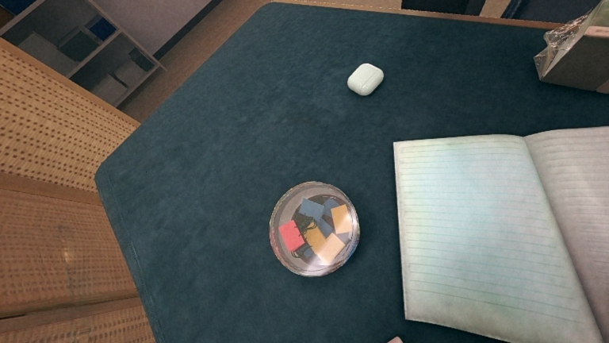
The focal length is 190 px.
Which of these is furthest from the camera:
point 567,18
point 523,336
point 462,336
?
point 567,18

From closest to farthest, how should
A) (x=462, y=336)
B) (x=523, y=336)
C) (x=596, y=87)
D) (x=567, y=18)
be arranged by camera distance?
(x=523, y=336), (x=462, y=336), (x=596, y=87), (x=567, y=18)

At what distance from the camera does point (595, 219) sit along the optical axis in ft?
0.562

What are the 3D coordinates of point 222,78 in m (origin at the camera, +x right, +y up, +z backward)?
(-0.219, 0.248, -0.501)

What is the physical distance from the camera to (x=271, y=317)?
235 millimetres

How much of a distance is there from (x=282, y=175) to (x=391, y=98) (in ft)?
0.721

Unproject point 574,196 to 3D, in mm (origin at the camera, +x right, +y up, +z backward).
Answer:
(263, -24, -183)

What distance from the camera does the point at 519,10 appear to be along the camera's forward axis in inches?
15.41

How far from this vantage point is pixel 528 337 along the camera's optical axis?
15.7 cm

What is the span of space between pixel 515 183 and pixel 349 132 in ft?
0.663

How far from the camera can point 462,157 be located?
0.230m

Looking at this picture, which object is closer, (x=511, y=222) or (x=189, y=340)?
(x=511, y=222)

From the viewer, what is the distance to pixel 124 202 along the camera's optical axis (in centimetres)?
41.8

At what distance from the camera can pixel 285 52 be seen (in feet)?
1.503

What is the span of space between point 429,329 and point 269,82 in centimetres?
48.2

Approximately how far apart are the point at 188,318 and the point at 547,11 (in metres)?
0.828

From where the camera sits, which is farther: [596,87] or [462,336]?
[596,87]

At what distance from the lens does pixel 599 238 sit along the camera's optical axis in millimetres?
166

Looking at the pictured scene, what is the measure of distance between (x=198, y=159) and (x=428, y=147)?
41.8 cm

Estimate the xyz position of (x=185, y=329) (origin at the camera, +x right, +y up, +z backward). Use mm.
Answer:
(-165, -221, -262)

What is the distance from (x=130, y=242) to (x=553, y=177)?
634 mm

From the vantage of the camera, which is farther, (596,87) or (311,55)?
(311,55)

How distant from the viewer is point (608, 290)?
6.07 inches
